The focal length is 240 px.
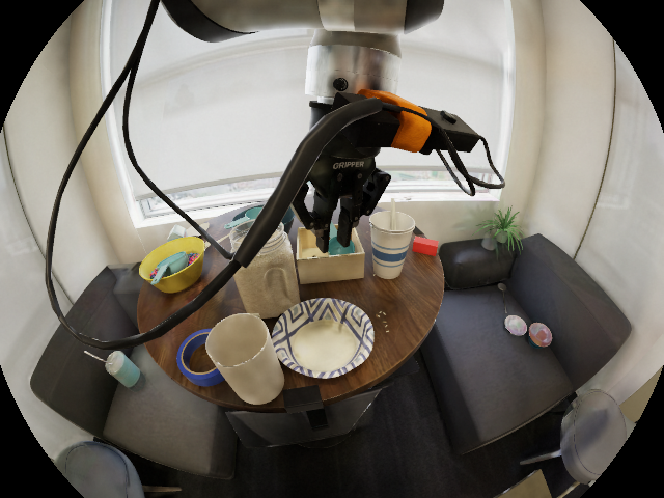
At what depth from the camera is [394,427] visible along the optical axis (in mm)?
1041

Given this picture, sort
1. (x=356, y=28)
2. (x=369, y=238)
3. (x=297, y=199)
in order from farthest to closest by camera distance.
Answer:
(x=369, y=238) → (x=297, y=199) → (x=356, y=28)

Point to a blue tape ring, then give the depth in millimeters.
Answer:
[211, 375], 282 millimeters

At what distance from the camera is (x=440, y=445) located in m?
0.904

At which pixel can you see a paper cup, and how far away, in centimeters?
(389, 261), 45.7 centimeters

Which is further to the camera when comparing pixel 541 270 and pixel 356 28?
pixel 541 270

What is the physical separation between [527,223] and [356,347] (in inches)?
73.78

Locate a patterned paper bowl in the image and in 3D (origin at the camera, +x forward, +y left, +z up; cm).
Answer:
(331, 344), at (35.7, 0.1, -14.9)

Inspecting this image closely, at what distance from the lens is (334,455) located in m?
0.928

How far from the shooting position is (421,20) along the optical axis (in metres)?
0.088

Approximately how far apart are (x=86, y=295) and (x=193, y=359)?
1.280 meters

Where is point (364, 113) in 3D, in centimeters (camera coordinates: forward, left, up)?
(10.9, -1.7, 6.9)

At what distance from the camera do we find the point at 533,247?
1.135m

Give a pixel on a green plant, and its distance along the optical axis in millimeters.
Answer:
(503, 233), 1362 millimeters

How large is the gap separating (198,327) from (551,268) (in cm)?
159.1

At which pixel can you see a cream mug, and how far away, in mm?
(249, 369), 228 mm

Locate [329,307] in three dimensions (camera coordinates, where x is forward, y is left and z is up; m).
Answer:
(0.393, 0.004, -0.097)

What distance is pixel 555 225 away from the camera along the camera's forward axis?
1154mm

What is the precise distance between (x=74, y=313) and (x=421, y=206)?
2.109 metres

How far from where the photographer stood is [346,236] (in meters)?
0.303

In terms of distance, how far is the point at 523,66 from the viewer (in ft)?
2.851

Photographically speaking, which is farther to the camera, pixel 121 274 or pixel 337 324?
pixel 121 274
